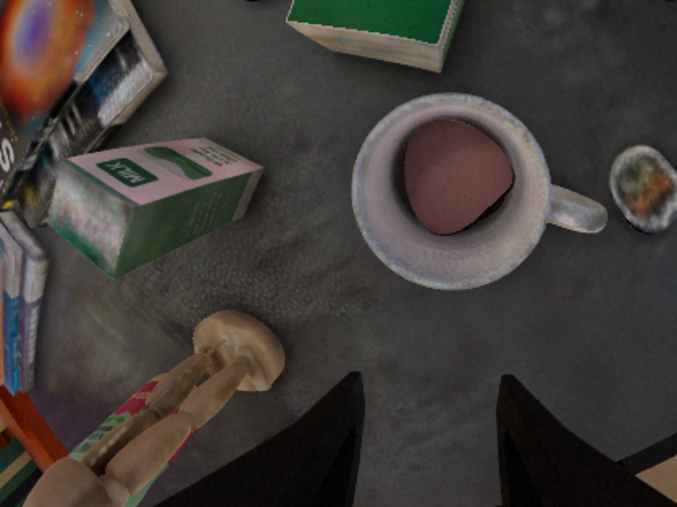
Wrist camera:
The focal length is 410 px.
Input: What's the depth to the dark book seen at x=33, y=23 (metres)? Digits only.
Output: 0.238
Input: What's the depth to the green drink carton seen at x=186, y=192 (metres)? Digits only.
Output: 0.185
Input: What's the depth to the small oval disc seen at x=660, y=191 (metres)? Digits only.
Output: 0.196
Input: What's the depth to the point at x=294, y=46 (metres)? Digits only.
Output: 0.240
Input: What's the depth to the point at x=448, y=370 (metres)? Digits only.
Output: 0.271
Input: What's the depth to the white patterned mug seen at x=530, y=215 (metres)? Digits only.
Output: 0.156
